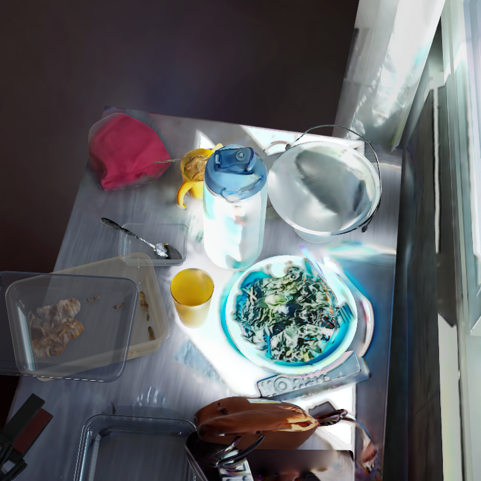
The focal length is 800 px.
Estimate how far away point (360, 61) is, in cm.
166.6
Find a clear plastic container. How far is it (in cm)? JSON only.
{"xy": [49, 305], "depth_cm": 127.9}
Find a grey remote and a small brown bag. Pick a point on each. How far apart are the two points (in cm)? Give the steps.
Grey remote: at (314, 379), depth ≈ 139.8 cm
Small brown bag: at (265, 432), depth ≈ 121.1 cm
Gap across the image ≈ 10.2 cm
Depth gap = 139.8 − 121.1 = 18.7 cm
Straight-line distance = √(gap across the image² + depth gap²) = √(10.2² + 18.7²) = 21.3 cm
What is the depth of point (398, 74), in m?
1.532
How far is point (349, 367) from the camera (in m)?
1.410
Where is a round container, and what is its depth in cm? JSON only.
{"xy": [314, 193], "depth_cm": 158.4}
